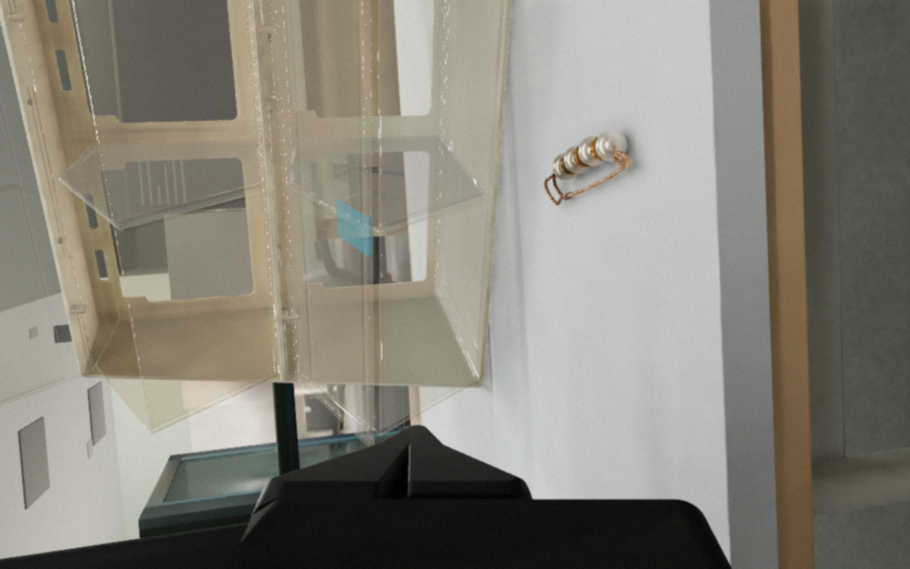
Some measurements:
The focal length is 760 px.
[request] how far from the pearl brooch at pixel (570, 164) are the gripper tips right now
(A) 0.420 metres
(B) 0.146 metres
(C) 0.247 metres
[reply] B
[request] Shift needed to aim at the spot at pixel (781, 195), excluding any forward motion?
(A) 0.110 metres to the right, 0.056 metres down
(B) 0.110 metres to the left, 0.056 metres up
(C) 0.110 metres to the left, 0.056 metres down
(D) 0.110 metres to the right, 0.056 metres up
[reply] D
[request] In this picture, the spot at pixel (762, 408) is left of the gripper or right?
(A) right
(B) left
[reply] A
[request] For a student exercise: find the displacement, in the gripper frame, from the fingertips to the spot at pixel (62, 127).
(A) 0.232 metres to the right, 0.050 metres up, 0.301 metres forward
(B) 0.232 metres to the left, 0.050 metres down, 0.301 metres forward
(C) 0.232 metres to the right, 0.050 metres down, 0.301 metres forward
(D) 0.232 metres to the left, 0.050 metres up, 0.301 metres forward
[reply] D
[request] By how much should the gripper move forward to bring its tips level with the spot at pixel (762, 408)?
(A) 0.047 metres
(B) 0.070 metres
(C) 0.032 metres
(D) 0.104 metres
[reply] C
